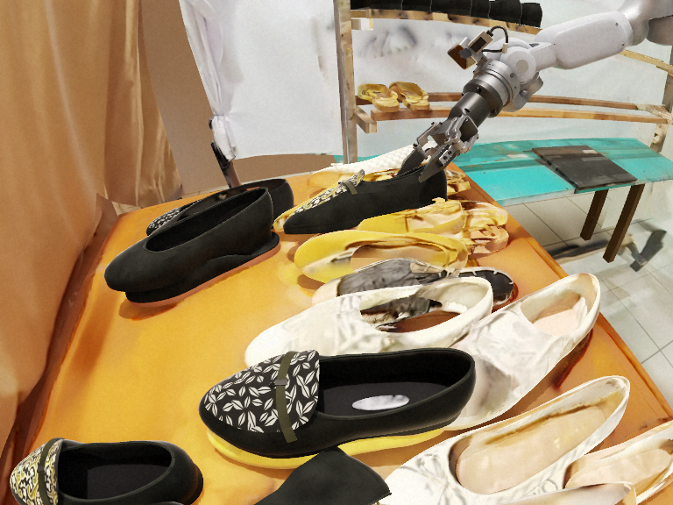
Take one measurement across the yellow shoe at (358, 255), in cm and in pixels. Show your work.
Real span ≈ 22.0 cm
Endpoints: (294, 257), (467, 252)
Span in pixels = √((467 − 294)² + (257 − 252)²) = 173 px
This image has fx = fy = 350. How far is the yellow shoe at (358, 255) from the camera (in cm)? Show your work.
Distance = focal length × real span / span in pixels = 350 × 22.0 / 173 = 44.5 cm
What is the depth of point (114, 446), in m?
0.239
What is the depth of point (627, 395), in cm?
21.2
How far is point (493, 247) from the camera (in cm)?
46.5
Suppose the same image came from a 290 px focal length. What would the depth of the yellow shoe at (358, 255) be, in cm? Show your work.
Distance = focal length × real span / span in pixels = 290 × 22.0 / 173 = 36.9 cm
